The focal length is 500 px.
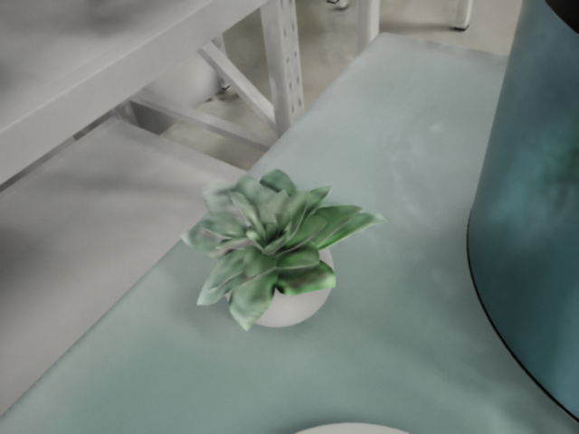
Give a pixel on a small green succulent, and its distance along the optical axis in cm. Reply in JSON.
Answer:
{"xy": [287, 226], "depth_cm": 26.2}

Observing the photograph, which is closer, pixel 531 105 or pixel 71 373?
pixel 531 105

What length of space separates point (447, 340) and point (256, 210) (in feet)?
0.434

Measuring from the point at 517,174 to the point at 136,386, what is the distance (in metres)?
0.228

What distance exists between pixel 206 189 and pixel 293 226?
2.38 inches

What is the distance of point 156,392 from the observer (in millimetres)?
283

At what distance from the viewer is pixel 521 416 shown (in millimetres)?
255

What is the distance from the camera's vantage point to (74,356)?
0.304m

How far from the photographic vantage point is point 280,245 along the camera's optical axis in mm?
261

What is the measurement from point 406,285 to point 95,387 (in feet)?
0.639

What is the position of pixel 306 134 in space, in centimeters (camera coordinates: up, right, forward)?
(7.1, 1.4, 43.4)

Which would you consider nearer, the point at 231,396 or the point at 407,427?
the point at 407,427

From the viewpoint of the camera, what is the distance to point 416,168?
0.390 metres

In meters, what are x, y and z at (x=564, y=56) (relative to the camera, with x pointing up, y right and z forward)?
(0.052, 0.090, 0.164)

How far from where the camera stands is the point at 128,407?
278mm

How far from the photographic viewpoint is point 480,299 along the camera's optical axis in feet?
0.887

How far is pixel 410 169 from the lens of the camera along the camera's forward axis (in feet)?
1.280
